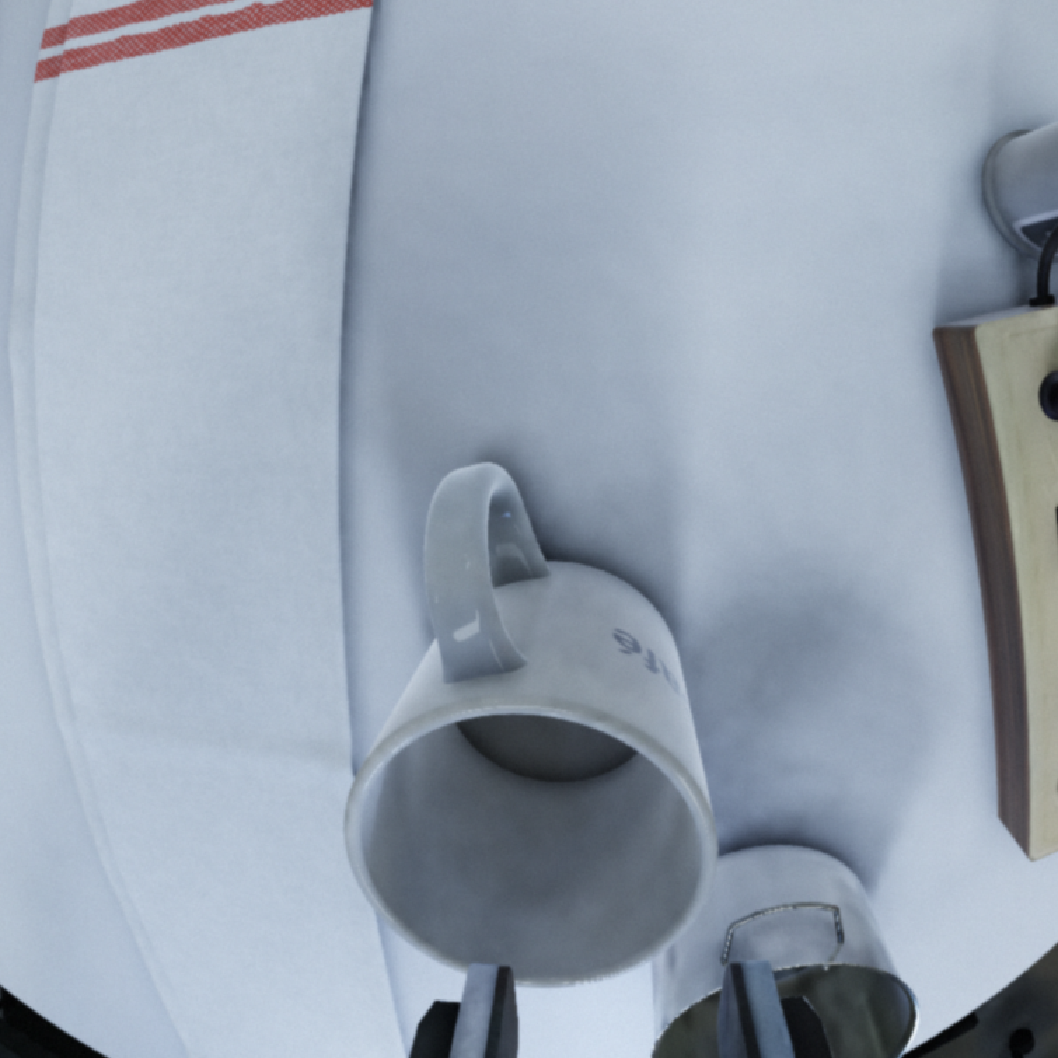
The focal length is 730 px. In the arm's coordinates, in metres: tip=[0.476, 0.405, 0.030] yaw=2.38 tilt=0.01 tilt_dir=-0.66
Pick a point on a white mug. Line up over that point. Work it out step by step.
White mug: at (590, 823)
Going straight down, the gripper lands at: (615, 675)
Gap right in the image: about -0.007 m
Gap up in the image: about -0.039 m
Image right, in the arm's axes = (cos(yaw), sin(yaw)) = (cos(2.38), sin(2.38)) = (-0.724, 0.690)
Image up, in the arm's axes = (-sin(yaw), cos(yaw)) = (-0.690, -0.724)
Move = gap right * image right + gap up * image up = -0.007 * (-0.724, 0.690) + (-0.039) * (-0.690, -0.724) = (0.032, 0.023) m
Goal = tip + move = (0.476, 0.405) + (0.032, 0.023) = (0.508, 0.428) m
Distance to move = sqrt(0.032^2 + 0.023^2) = 0.039 m
Already lined up (within 0.02 m)? 0.039 >= 0.02, so no
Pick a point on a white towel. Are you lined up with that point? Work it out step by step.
White towel: at (213, 433)
Going straight down, the gripper lands at: (615, 675)
Gap right in the image: about -0.130 m
Gap up in the image: about 0.080 m
Image right, in the arm's axes = (cos(yaw), sin(yaw)) = (cos(2.38), sin(2.38)) = (-0.724, 0.690)
Image up, in the arm's axes = (-sin(yaw), cos(yaw)) = (-0.690, -0.724)
Move = gap right * image right + gap up * image up = -0.130 * (-0.724, 0.690) + 0.080 * (-0.690, -0.724) = (0.039, -0.148) m
Goal = tip + move = (0.476, 0.405) + (0.039, -0.148) = (0.515, 0.257) m
Distance to move = sqrt(0.039^2 + (-0.148)^2) = 0.153 m
Lined up (within 0.02 m)? 0.153 >= 0.02, so no
